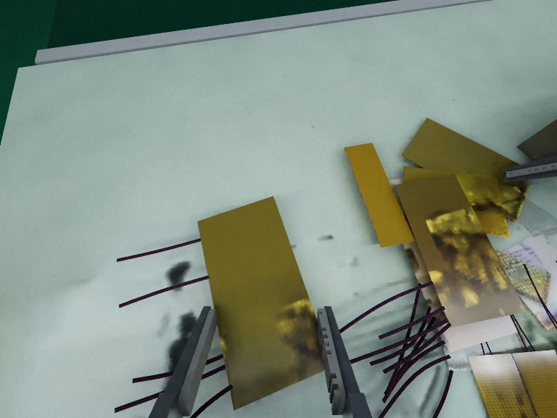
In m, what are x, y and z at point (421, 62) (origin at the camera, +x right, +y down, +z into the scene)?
(0.154, -0.158, 0.258)

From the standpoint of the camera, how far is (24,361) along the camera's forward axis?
0.507 ft

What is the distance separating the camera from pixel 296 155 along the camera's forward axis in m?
0.214

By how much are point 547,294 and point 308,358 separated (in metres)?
0.178

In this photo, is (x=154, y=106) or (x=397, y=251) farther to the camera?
(x=154, y=106)

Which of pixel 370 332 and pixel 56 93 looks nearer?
pixel 370 332

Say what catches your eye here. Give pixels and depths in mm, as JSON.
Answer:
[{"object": "yellow strip", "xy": [273, 361], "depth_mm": 121}]

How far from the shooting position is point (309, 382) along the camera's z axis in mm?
150

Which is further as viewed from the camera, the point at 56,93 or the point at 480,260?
the point at 56,93

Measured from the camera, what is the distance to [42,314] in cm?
16.5

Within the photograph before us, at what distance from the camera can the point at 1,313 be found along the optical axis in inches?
6.51

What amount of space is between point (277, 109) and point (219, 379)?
0.225 m

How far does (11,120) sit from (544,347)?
18.55 inches

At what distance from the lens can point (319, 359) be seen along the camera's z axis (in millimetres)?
121

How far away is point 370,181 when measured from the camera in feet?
0.608

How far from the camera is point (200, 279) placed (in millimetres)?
137

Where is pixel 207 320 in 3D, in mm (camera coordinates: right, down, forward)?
(-35, 56, 120)

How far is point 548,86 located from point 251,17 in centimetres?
33.5
